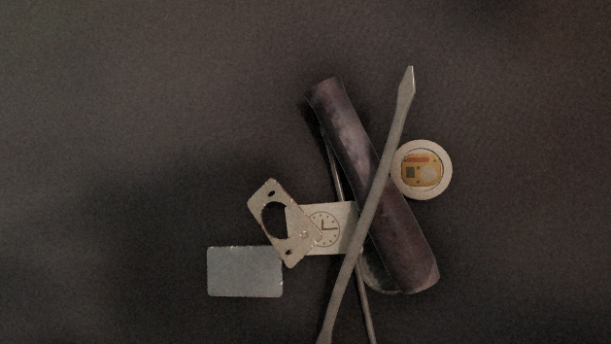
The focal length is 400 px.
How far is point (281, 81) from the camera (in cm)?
15.7
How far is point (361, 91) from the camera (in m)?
0.153
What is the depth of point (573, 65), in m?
0.143
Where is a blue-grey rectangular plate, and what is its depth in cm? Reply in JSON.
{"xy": [230, 265], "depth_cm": 15.7}
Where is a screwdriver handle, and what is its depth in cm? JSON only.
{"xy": [393, 246], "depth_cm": 13.2}
